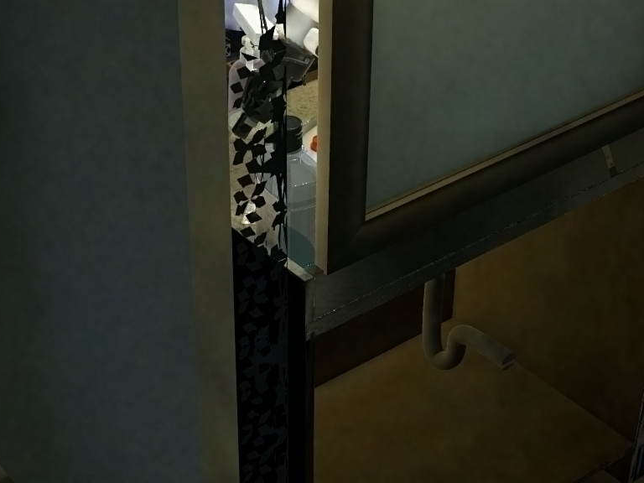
- nearest to cam (the surface at (409,261)|the surface at (340,10)): the surface at (340,10)
- the surface at (430,139) range from camera: 7 ft
- farther one between the surface at (562,436) and the surface at (312,372): the surface at (562,436)
